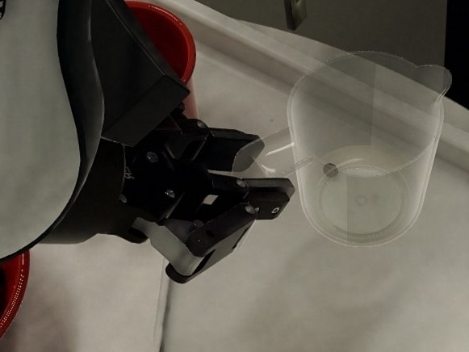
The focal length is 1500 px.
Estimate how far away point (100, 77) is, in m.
0.60
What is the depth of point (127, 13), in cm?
62.2
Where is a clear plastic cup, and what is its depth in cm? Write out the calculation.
Position in the image: (355, 182)
Opposite edges: (316, 229), (361, 51)
Size in the image = √((361 − 316)² + (229 − 51)²) = 184 px
Actual size ≈ 10.2 cm
Distance = focal length × actual size ÷ size in the image = 1500 × 10.2 ÷ 184 = 83.2 cm
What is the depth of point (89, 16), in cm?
47.4
